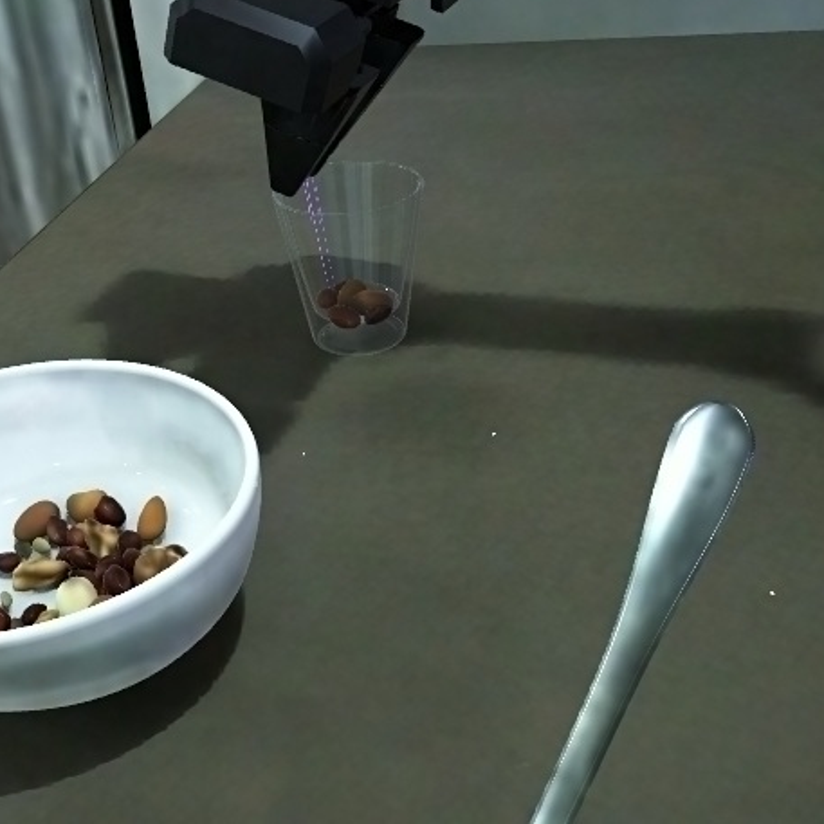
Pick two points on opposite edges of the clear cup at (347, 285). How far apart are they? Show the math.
True size ≈ 10.3 cm
Endpoints: (347, 160), (347, 354)
Size in the image = 354 - 160 = 194 px
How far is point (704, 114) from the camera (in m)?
0.854
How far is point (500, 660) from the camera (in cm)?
38.1
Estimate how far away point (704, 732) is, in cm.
34.6
